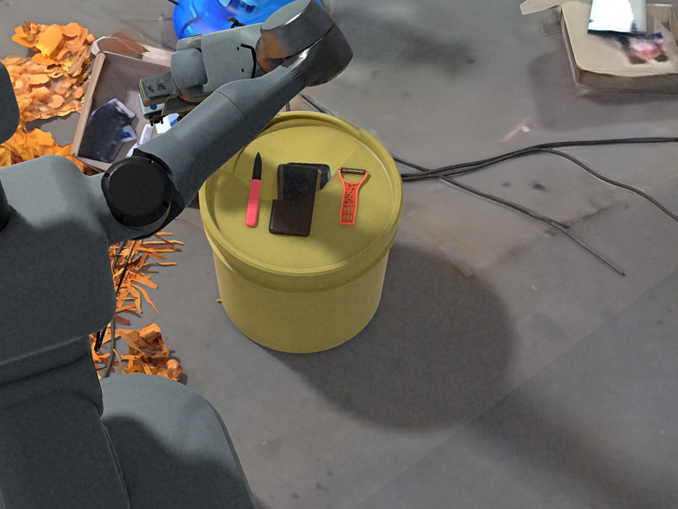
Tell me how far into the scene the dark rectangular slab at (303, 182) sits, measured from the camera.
10.3 feet

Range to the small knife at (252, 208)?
10.1 feet

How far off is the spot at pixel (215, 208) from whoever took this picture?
10.2 feet

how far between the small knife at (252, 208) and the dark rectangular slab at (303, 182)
0.3 feet

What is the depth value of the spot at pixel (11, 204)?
8.0 feet

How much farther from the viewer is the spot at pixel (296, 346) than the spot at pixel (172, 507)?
1.5 feet

